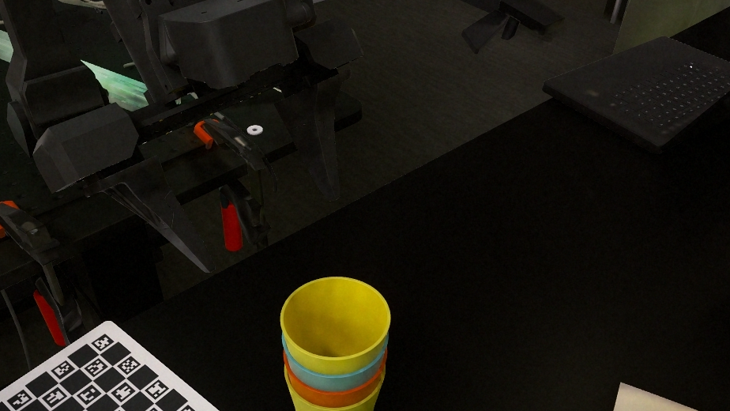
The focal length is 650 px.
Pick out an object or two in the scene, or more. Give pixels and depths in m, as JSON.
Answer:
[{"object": "orange cup", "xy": [351, 397], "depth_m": 0.471}, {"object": "yellow cup", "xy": [323, 328], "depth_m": 0.520}, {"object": "light blue cup", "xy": [317, 379], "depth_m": 0.456}]

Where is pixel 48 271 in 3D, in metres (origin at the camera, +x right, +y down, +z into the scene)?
(-0.279, 0.058, 0.577)

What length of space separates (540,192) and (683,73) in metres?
0.436

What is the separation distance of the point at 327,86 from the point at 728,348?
0.506m

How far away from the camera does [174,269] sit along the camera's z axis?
5.666ft

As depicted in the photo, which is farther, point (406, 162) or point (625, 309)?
point (406, 162)

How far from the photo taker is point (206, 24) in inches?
11.15

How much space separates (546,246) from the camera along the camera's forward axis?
0.741 metres

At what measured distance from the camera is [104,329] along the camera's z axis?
620 millimetres

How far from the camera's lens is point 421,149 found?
2.203 meters

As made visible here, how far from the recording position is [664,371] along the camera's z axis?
609 millimetres

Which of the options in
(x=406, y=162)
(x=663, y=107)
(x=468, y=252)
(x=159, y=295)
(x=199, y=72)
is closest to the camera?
(x=199, y=72)

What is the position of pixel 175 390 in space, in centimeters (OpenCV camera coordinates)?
(-16.6, 16.1, 57.1)

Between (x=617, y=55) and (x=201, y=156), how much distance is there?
75.5 cm

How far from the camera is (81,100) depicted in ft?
2.049

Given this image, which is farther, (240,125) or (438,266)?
(240,125)

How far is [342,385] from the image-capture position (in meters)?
0.460

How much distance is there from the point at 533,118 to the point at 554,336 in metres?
0.418
